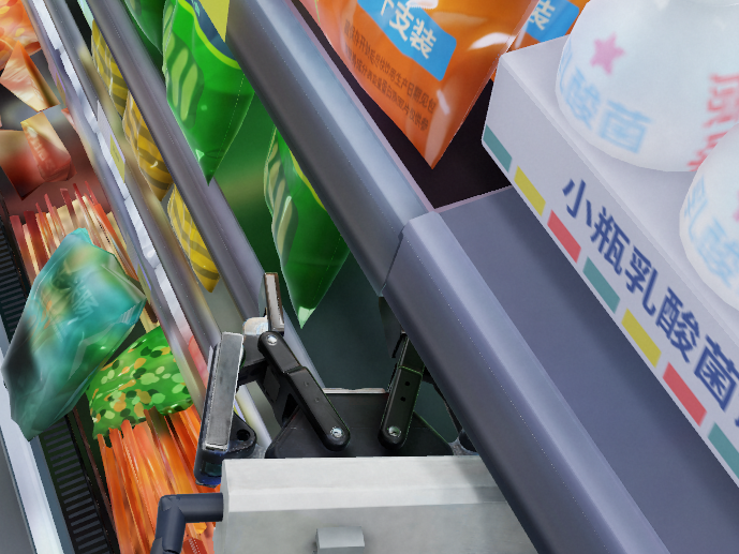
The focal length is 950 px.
Question: Point (353, 59) and point (195, 473): which is further from the camera?
Answer: point (195, 473)

Question: point (303, 519) or point (331, 424) nearer to camera
Answer: point (303, 519)

Question: In three-dimensional space, how far apart are point (303, 519) and point (353, 59), in mm? Just the number.
Answer: 150

Question: quick check: point (683, 324) or point (484, 488) closer to cam?
Answer: point (683, 324)

Question: the camera and point (310, 524) less than 120 mm apart?
Answer: no

Question: Estimate how far point (484, 488) lies from point (310, 524) in the physical scene. In mm, please. Just the number.
Answer: 56

